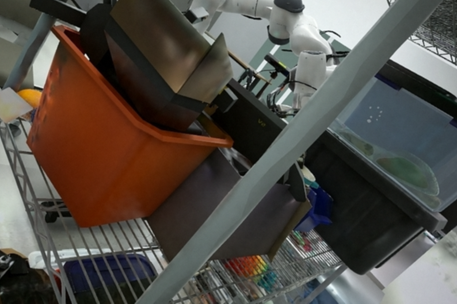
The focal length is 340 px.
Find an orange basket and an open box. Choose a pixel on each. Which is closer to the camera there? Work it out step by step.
Orange basket: at (139, 165), depth ~ 47.0 cm
Open box: at (138, 80), depth ~ 42.1 cm
Depths: 42.1 < 47.0
Answer: open box
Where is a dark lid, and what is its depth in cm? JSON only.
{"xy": [399, 76], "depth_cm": 105.2}
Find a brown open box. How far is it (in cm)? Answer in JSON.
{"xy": [155, 10], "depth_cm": 38.1}
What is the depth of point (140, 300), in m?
0.332
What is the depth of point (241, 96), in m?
0.589
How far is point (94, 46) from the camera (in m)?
0.528
